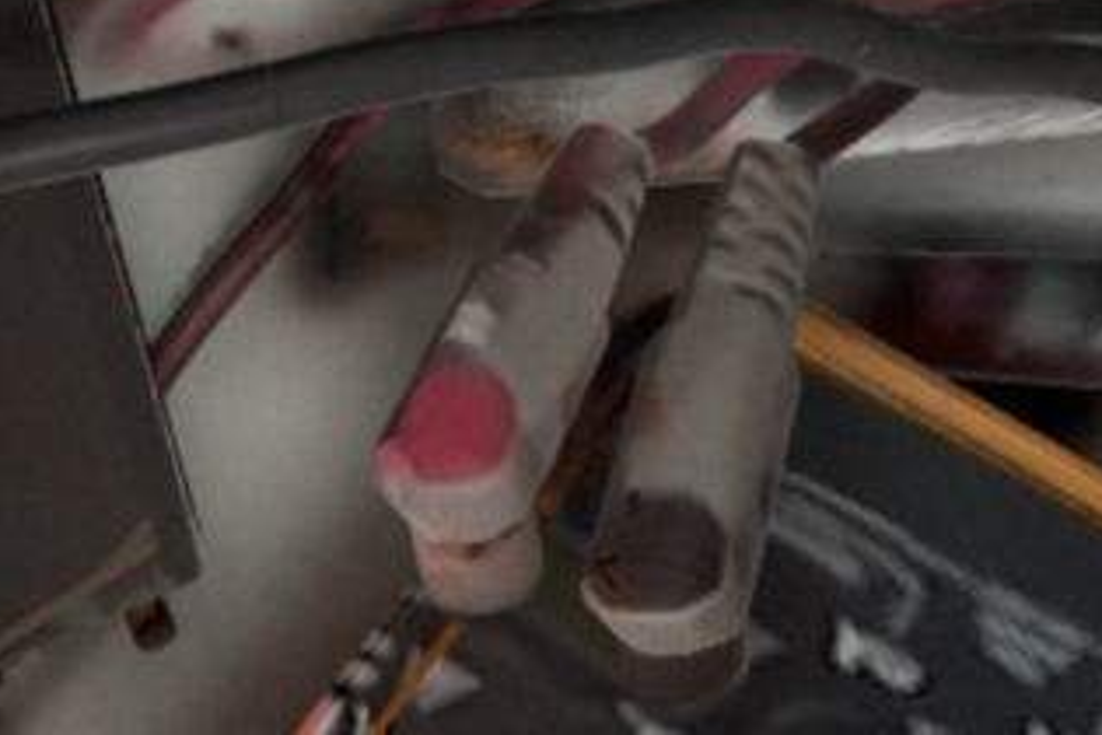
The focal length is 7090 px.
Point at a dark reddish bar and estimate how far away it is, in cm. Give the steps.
Pixel: (1058, 330)
Opposite edges: (1011, 380), (1013, 252)
Size in the image = √((1013 - 1011)² + (380 - 252)²) = 128 px
Physical size ≈ 1.1 cm
Depth = focal length · physical size / size in the image = 7090 · 1.1 / 128 = 60.9 cm
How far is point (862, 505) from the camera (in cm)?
59.0
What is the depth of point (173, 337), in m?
0.629
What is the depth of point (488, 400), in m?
0.565
